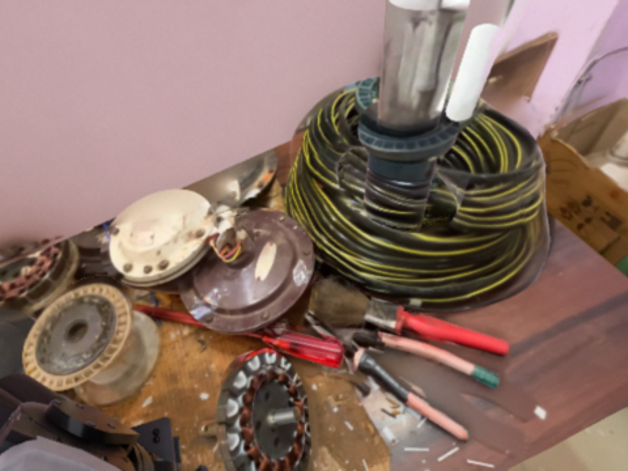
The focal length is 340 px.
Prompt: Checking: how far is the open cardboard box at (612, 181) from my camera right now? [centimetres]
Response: About 86.3 centimeters.

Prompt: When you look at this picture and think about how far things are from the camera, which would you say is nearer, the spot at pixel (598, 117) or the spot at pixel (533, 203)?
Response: The spot at pixel (533, 203).

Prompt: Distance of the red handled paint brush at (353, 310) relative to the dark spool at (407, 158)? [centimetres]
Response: About 18.8 centimeters.

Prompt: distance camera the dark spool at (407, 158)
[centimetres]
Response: About 36.7 centimeters.

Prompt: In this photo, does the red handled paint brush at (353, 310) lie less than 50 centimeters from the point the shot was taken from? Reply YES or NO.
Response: YES.

